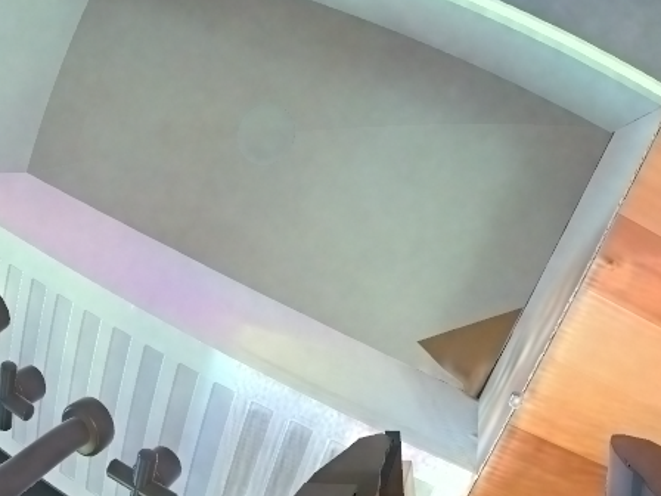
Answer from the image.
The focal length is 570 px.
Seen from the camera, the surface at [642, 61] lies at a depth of sixty-four centimetres.
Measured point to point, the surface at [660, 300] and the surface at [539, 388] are six centimetres apart.
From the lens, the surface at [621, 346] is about nineteen centimetres away.
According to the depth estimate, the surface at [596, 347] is nineteen centimetres from the camera.
